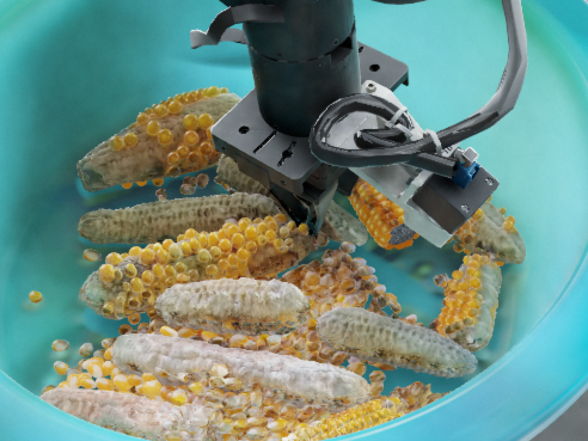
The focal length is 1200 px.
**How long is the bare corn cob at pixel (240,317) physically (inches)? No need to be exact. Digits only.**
4

